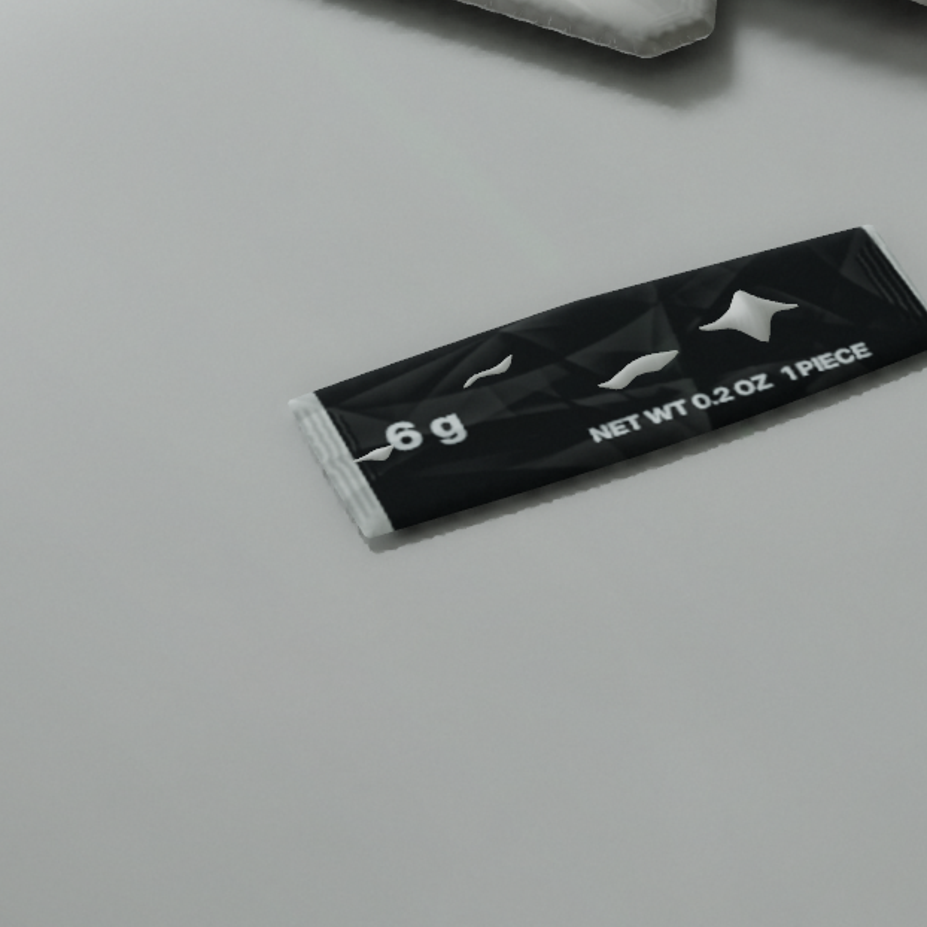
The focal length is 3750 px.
How long is the flat black strip at pixel (629, 406) from one end to the other?

113 mm

How far from the camera would you say the flat black strip at pixel (629, 406) is?

652 mm

